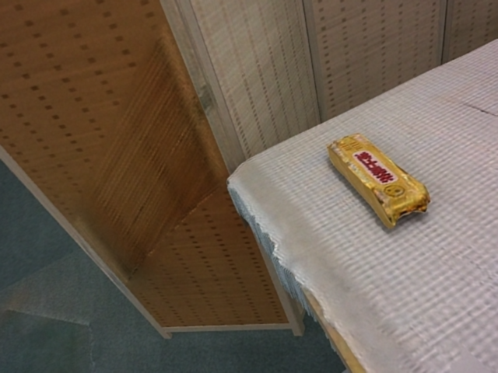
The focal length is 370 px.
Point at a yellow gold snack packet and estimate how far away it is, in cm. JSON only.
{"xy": [388, 203], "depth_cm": 46.6}
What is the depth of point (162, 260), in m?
0.99
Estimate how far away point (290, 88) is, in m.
0.93
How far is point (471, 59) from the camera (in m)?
0.73
